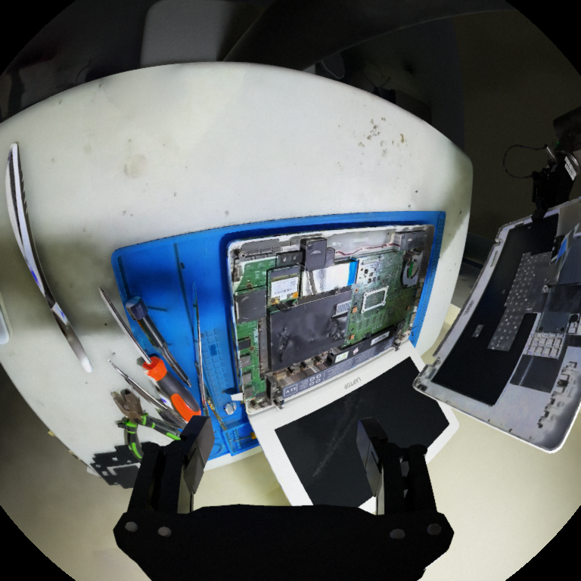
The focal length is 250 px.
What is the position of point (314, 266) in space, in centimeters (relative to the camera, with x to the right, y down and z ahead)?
(2.2, -2.2, 22.5)

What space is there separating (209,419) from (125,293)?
11.8cm

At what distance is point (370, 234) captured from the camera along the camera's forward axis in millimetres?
262

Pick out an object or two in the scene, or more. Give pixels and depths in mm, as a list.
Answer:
- flat black sheet [128,481]: 224 mm
- thin metal tweezers [195,312]: 193 mm

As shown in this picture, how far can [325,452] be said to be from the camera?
0.829 feet

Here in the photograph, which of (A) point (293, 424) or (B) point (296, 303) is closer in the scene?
(B) point (296, 303)

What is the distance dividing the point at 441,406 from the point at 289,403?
0.26 meters

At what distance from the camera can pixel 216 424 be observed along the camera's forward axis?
26.2 centimetres

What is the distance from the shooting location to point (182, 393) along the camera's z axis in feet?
0.64

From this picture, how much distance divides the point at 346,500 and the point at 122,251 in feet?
1.11

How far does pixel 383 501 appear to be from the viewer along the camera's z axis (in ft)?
0.17

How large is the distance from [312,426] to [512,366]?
0.23 m

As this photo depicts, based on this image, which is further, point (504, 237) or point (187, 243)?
point (504, 237)

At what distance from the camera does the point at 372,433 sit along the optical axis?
9.0cm

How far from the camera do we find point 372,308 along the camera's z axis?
30.5 cm

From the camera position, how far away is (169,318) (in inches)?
7.35

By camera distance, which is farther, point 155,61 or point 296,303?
point 155,61

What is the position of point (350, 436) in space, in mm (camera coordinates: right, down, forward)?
(76, 185, 271)
